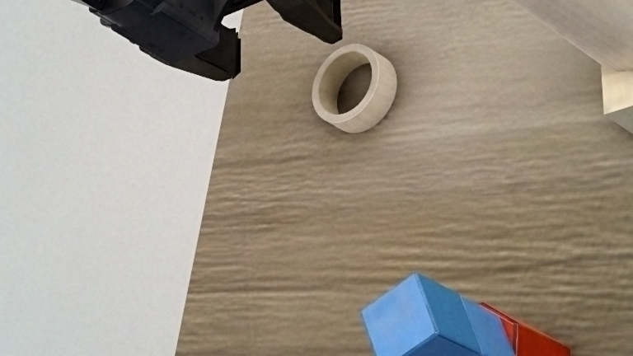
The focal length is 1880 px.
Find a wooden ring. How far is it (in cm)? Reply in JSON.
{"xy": [372, 114], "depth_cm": 89.4}
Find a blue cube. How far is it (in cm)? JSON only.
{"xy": [493, 330], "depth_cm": 75.0}
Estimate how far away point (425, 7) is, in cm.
90.7
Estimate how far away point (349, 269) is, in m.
0.882
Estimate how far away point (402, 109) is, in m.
0.894
